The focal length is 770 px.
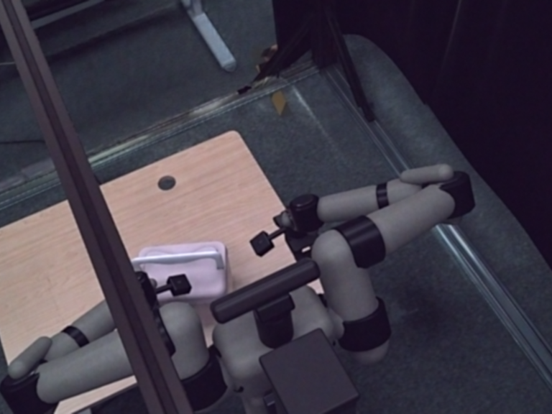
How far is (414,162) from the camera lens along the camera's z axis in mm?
2898

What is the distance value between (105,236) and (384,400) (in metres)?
2.070

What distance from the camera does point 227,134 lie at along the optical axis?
2228mm

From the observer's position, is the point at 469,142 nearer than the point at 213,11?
Yes

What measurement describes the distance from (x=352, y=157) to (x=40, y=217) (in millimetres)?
1268

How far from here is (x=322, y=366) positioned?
115.9cm

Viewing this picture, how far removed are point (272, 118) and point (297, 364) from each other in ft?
6.583

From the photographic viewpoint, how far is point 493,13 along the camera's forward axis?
8.026 feet

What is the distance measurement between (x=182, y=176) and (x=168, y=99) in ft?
3.643

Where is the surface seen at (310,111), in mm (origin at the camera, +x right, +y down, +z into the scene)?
(139, -380, 3085)

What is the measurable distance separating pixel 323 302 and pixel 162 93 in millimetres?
2057

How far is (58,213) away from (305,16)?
1.378 m

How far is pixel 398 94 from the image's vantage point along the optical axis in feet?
10.169

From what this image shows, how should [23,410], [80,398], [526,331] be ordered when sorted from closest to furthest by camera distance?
[23,410] → [80,398] → [526,331]

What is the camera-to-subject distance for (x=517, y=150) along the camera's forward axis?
2.597 metres

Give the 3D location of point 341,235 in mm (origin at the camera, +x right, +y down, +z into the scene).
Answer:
(108, 47, 1289)

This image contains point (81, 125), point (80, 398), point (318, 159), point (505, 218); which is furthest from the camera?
point (81, 125)

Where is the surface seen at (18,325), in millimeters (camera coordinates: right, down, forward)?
(-645, 298, 1921)

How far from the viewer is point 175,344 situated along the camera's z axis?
48.09 inches

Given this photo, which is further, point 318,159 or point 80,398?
point 318,159

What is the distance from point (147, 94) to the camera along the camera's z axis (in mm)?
3213

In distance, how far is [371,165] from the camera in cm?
290.6

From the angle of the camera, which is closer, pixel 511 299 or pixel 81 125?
pixel 511 299
